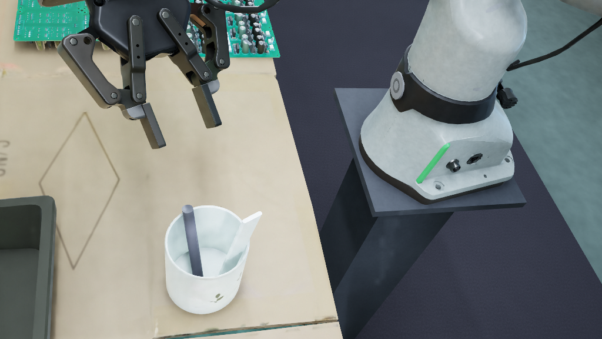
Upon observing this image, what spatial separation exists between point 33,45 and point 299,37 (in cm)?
144.8

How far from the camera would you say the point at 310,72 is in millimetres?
1971

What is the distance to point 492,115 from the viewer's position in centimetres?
64.0

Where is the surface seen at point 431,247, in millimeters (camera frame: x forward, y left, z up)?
(1577, -404, -241)

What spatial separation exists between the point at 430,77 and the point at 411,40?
1759 mm

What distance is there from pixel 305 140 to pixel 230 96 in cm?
100.2

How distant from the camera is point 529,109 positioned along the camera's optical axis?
2104mm

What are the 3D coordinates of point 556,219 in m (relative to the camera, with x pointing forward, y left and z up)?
(1.753, -0.878, -0.171)

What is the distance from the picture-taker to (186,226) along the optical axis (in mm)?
511

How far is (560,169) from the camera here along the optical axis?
1919 millimetres

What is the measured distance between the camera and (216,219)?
1.778 feet

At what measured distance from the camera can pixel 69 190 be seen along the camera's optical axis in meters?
0.60

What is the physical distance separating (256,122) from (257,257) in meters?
0.22

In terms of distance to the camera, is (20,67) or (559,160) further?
(559,160)

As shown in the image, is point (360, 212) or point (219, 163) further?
point (360, 212)

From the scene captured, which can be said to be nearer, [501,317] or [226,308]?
[226,308]

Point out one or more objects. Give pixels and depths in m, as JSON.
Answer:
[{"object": "dark cylindrical rod", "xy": [191, 242], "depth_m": 0.520}, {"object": "white flat stick", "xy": [242, 231], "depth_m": 0.458}]

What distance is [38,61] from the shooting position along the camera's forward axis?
28.34 inches
